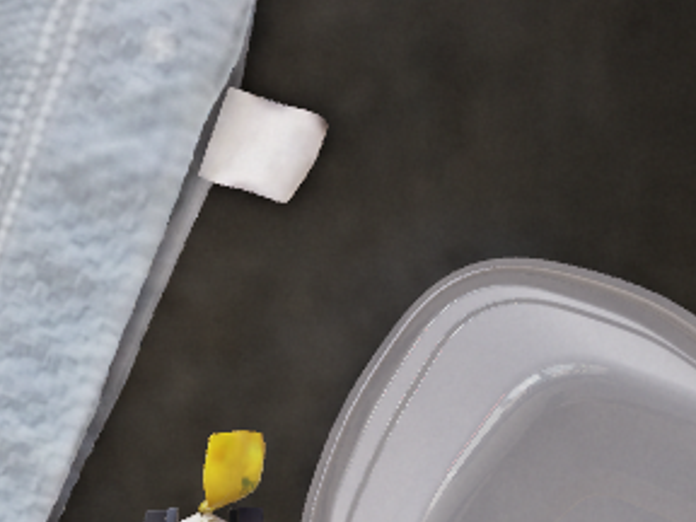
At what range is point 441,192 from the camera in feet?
0.843

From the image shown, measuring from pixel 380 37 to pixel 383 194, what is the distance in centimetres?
6.0

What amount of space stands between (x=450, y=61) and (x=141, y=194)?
127 mm

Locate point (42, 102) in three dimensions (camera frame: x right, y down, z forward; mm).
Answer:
(-112, -58, 211)

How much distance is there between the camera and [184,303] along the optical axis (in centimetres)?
24.7

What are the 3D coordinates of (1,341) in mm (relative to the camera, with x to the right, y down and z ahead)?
(-134, 31, 229)

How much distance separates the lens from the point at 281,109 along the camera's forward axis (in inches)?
9.03

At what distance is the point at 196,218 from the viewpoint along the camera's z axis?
24.0cm

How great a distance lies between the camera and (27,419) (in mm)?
236

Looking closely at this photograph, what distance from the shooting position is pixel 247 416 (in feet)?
0.867

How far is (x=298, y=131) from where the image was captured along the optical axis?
0.763 feet

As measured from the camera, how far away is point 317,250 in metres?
0.253
